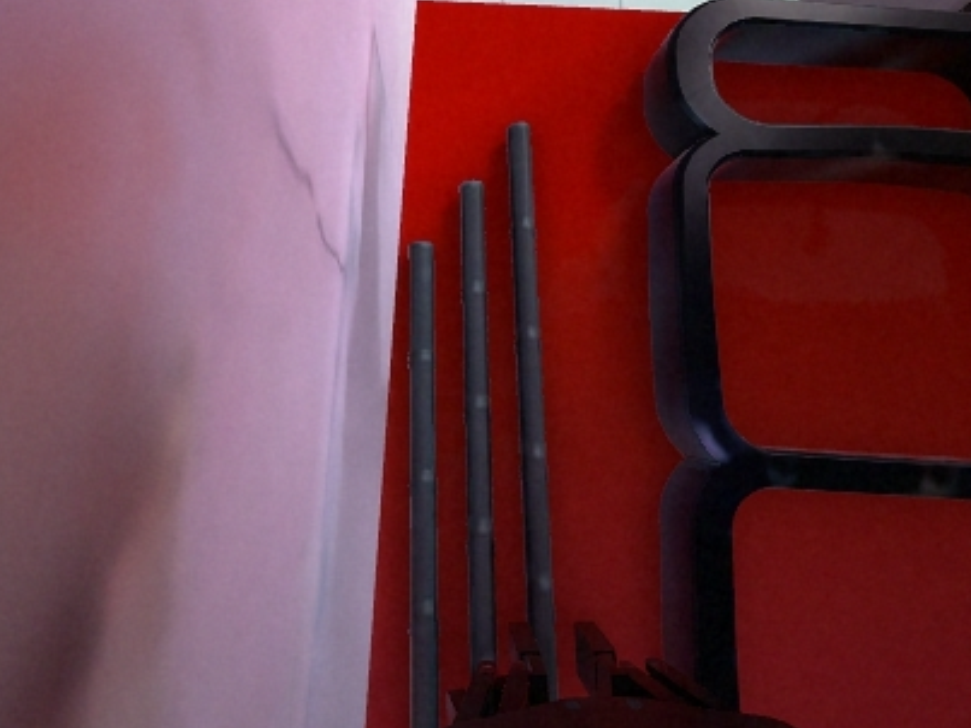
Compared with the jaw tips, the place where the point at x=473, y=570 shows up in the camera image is higher.
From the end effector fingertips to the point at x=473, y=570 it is 3.8 cm.
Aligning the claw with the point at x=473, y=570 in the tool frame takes 2.8 cm left and 2.4 cm up.
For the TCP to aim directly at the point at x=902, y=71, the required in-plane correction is 19.3 cm right and 25.4 cm up.
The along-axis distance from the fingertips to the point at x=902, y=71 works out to 1.9 cm.
